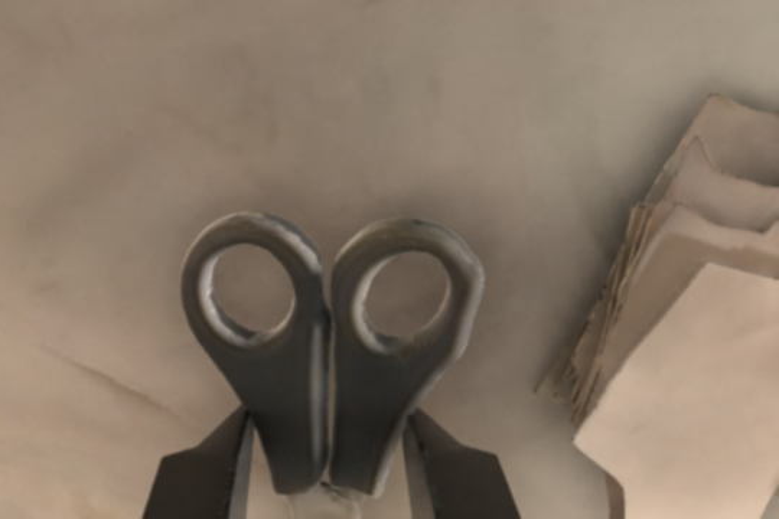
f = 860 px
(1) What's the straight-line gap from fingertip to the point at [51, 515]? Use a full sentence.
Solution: The separation between the fingertips and the point at [51, 515] measures 8.7cm.
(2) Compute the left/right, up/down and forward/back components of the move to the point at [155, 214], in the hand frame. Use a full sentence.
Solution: My fingers reach the point at [155, 214] once I move 3.6cm left, 4.0cm up and 1.2cm forward.
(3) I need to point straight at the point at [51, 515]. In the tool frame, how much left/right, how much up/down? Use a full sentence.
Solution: The alignment correction needed for the point at [51, 515] in the gripper's own frame is 7.0cm left and 4.4cm down.
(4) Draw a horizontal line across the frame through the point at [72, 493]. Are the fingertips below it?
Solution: No.
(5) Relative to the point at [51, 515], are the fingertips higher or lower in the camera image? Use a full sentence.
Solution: The fingertips are higher in the camera image.
